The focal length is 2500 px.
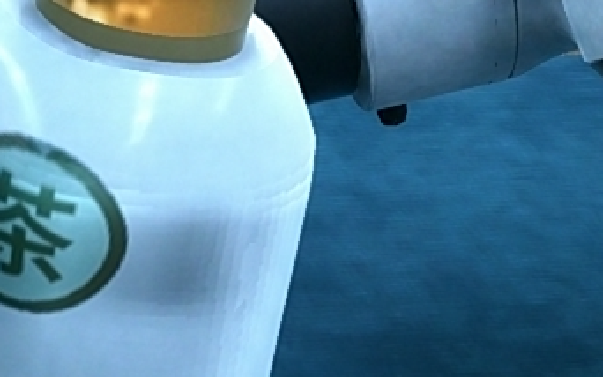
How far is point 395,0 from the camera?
741mm

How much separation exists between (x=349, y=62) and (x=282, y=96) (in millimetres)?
373

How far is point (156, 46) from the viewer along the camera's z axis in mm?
372

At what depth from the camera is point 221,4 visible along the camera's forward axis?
374 millimetres

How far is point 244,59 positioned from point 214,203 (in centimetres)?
2.5

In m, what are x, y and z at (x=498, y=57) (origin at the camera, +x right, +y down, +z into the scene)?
(0.060, -0.040, 0.762)

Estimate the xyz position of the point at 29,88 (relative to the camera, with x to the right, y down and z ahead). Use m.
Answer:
(-0.040, -0.015, 0.369)

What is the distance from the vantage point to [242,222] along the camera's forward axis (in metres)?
0.376

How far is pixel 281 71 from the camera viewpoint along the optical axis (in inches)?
15.20

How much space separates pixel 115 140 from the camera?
0.365 m

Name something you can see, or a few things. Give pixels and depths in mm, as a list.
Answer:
- white bottle (37, 363): 379 mm

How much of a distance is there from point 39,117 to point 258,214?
3.7 cm

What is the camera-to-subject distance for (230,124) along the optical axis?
0.373 meters

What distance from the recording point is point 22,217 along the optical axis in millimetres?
368
